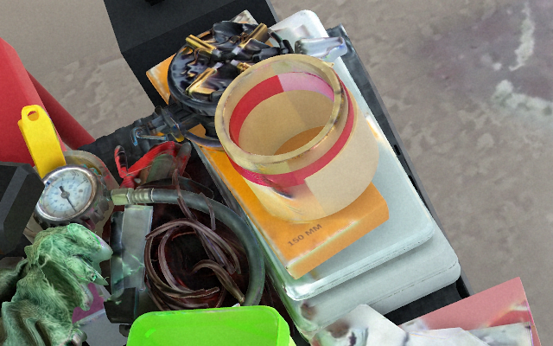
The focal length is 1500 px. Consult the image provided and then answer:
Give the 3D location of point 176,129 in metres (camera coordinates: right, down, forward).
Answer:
(-0.074, -0.032, 1.115)

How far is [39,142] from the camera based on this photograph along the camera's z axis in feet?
4.024

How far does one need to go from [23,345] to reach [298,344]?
215 millimetres

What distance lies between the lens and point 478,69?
6.979 feet

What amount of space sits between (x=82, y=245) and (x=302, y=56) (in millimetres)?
238

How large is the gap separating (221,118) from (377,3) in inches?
49.29

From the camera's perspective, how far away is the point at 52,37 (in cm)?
241.4

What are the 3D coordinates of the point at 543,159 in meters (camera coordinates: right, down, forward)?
(0.358, -0.018, 2.012)

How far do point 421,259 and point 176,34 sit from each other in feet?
1.280

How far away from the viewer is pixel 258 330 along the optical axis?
1055 millimetres

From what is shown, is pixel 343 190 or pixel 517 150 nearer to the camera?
pixel 343 190

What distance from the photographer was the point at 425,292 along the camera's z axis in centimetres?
111.8

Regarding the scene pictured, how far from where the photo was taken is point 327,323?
43.54 inches

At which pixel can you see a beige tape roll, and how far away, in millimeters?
[285, 61], 1047 millimeters

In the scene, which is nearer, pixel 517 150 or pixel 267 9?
pixel 267 9

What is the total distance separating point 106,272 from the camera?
123.3 cm

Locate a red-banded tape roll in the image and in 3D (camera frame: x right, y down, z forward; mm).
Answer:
(245, 108), at (-22, -46, 1065)

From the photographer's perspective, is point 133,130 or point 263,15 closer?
point 133,130

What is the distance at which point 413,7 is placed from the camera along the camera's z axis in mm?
2226
